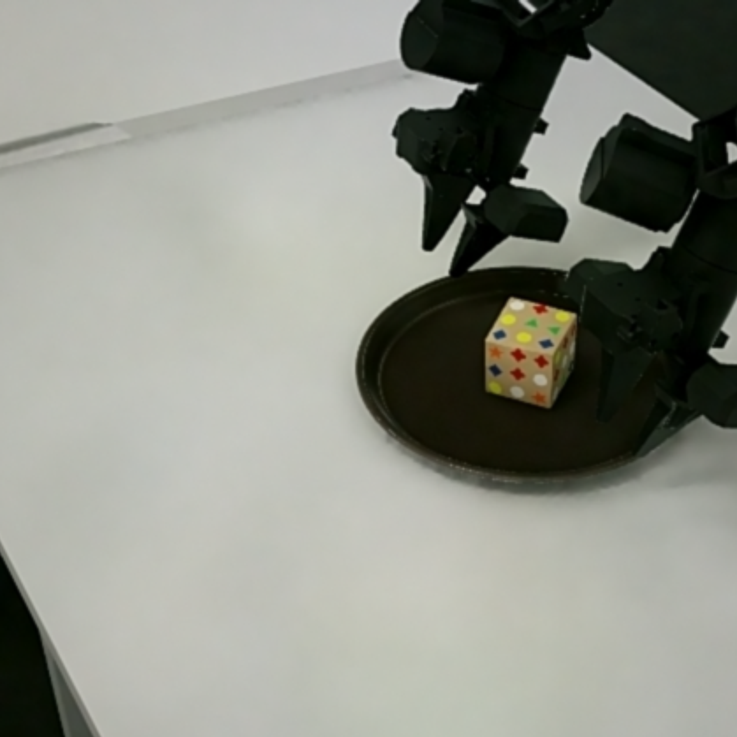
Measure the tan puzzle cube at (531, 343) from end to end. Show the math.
Real size ≈ 7.7 cm
Endpoints: (517, 399), (542, 304)
Size in pixels = √((542 - 517)² + (399 - 304)²) = 98 px
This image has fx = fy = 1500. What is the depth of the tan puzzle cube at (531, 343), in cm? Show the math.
Depth = focal length · real size / size in pixels = 1500 · 7.7 / 98 = 117.9 cm
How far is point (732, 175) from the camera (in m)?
0.960
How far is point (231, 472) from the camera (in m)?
1.128
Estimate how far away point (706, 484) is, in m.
1.118
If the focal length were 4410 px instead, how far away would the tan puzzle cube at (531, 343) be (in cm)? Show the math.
Depth = focal length · real size / size in pixels = 4410 · 7.7 / 98 = 346.5 cm
